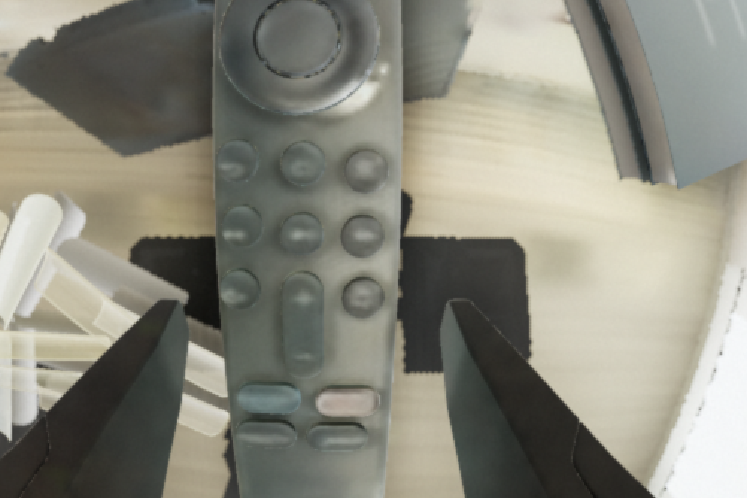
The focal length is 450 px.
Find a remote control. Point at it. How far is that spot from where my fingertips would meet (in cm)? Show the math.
Where the fingertips would meet: at (313, 319), depth ~ 8.7 cm
Remote control: at (295, 415), depth ~ 9.0 cm
Forward = object depth - fingertip depth = 9.0 - 8.7 = 0.3 cm
Right of the fingertips ~ -0.4 cm
Down from the fingertips ~ 2.1 cm
Distance = sqrt(forward**2 + right**2 + down**2) = sqrt(0.3**2 + (-0.4)**2 + 2.1**2) = 2.2 cm
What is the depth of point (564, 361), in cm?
10.8
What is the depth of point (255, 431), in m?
0.089
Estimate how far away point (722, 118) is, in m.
0.080
